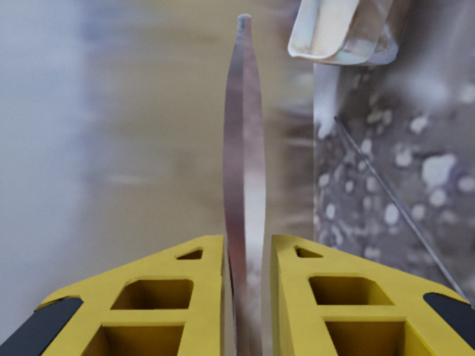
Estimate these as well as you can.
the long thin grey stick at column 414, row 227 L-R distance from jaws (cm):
right 15.1
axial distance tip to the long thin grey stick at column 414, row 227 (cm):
18.4
